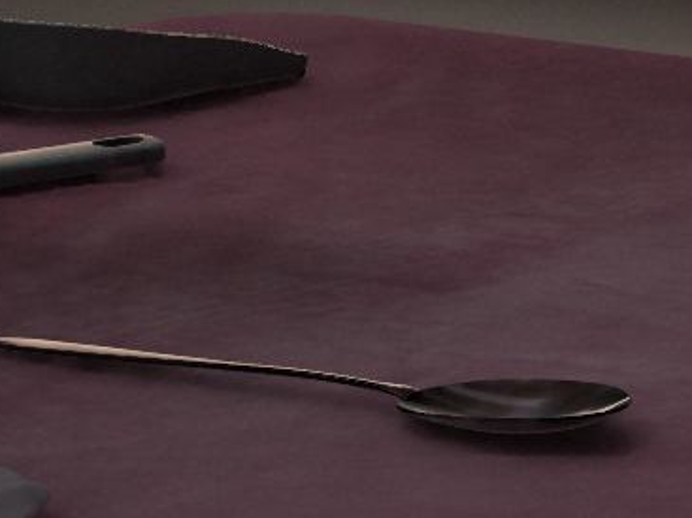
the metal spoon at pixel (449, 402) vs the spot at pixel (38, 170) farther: The spot at pixel (38, 170)
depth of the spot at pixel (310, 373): 629 millimetres
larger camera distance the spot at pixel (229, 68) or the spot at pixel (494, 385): The spot at pixel (229, 68)
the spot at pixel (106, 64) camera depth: 969 millimetres
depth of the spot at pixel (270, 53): 1029 millimetres
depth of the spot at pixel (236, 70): 1019 millimetres
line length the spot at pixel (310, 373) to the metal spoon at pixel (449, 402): 34 millimetres
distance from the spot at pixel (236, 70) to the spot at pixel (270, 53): 18 millimetres
